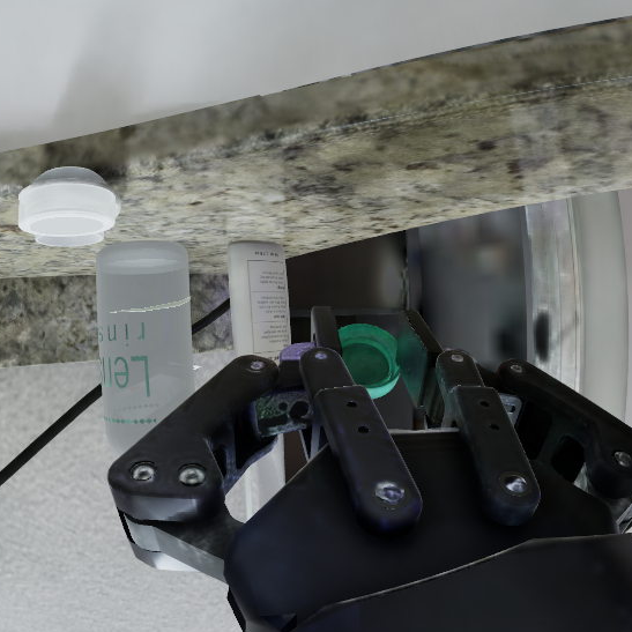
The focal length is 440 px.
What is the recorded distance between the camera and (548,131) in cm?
10.4

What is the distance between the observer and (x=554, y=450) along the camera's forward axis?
110 mm

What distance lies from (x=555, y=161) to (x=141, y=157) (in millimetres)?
132

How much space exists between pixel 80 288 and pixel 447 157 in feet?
1.070

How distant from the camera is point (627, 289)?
1391mm

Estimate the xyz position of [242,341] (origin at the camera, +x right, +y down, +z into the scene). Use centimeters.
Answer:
(-4.3, 1.5, 25.3)

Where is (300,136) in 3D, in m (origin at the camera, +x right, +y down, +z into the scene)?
(-0.003, -0.049, 0.116)

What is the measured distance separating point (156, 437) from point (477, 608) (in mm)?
73

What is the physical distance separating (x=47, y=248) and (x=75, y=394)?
18.6 centimetres

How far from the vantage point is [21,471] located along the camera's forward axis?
0.319m

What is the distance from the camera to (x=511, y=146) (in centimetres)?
11.7

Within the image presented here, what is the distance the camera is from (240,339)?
0.831ft

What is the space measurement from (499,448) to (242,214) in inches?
5.98

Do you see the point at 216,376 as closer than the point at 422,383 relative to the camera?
Yes

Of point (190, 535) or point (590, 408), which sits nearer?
point (190, 535)

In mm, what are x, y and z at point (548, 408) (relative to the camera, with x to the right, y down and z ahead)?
(66, 25, 112)

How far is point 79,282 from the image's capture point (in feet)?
1.131

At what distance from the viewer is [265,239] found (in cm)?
26.2

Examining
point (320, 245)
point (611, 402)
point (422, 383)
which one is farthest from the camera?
point (611, 402)

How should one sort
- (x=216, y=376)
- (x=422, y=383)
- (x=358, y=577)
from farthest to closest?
(x=422, y=383)
(x=216, y=376)
(x=358, y=577)

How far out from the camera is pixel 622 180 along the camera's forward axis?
0.136 meters

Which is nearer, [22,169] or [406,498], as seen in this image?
[406,498]

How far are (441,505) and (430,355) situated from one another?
2.56 inches
